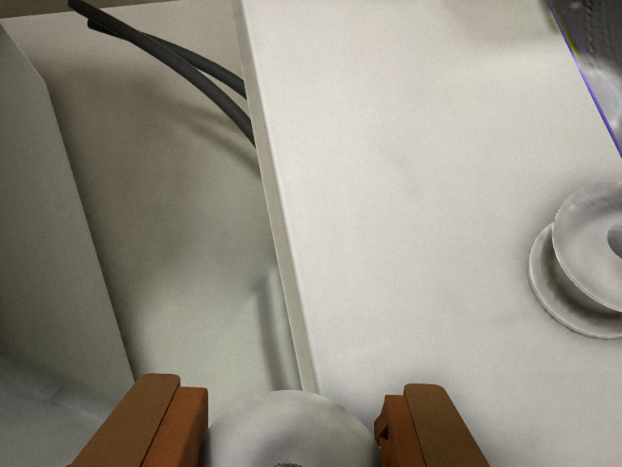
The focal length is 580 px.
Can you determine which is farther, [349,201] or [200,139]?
[200,139]

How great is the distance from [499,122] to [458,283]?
34mm

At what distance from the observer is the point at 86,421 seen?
0.530 ft

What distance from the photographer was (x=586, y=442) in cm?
8.3

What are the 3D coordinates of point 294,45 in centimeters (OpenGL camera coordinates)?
(-0.3, 3.7, -11.4)

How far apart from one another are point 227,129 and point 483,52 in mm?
156

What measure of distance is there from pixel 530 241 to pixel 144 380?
0.065 m

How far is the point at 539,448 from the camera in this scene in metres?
0.082

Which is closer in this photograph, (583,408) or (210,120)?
(583,408)

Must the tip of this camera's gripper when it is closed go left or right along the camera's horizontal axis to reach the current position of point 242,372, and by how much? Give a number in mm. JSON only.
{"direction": "left", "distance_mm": 22}

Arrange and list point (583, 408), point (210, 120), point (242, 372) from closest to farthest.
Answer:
point (583, 408), point (242, 372), point (210, 120)

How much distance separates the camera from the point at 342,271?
0.092m

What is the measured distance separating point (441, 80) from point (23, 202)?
12.3 cm

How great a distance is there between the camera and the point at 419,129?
4.17 inches

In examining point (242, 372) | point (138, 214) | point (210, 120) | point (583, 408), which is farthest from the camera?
point (210, 120)

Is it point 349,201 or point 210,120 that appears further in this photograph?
point 210,120

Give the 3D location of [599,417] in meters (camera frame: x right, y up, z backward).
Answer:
(0.042, -0.026, -0.084)

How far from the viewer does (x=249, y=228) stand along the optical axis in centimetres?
23.2

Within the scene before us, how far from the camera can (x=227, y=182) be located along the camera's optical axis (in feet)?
0.793

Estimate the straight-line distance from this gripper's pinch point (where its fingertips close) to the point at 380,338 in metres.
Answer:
0.028

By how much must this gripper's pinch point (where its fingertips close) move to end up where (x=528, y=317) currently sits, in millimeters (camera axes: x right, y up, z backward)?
(36, 9, -26)

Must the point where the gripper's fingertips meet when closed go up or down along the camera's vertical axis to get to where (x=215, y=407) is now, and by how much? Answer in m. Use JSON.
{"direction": "down", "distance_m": 0.037}

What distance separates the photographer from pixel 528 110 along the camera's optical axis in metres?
0.109

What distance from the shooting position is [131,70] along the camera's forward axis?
0.884ft

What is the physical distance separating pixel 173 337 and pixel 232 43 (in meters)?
0.145

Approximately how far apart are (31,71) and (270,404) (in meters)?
0.232

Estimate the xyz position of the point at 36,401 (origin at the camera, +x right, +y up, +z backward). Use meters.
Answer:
(-0.065, -0.040, -0.138)
